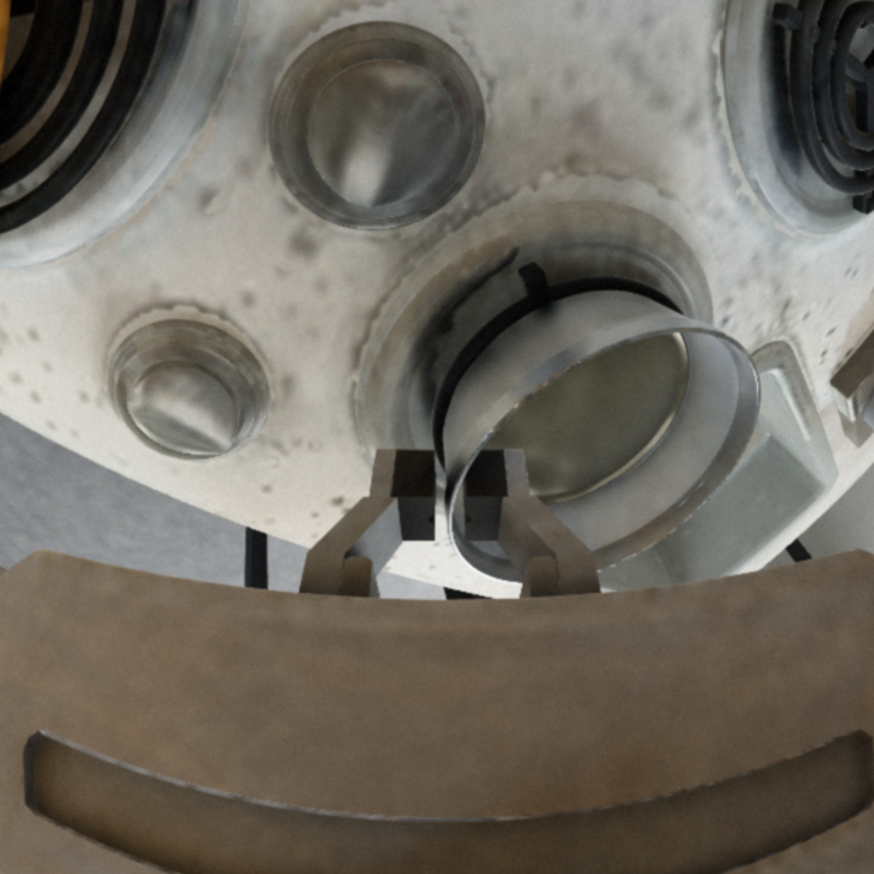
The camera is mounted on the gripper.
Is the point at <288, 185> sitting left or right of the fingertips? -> Easy: left.
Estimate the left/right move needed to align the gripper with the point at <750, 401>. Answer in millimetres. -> Approximately 86mm to the right.
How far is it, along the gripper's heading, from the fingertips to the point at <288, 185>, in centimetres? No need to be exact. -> That'd be 2cm.
